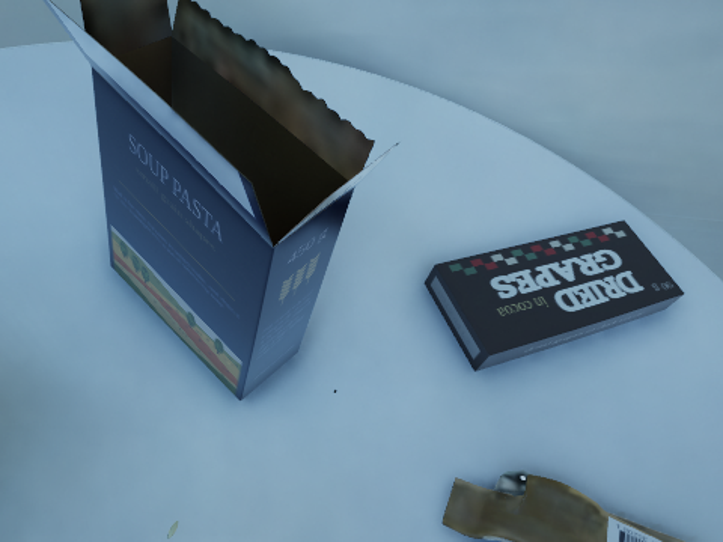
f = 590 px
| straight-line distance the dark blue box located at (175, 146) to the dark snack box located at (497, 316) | 8.2 inches |
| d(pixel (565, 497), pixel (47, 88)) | 15.5 inches |
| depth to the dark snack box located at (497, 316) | 13.3 inches |
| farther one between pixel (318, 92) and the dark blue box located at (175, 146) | Pixel (318, 92) |
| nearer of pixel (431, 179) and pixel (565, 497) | Pixel (565, 497) |
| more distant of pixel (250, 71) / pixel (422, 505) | Pixel (422, 505) |
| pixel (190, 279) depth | 10.0 inches |
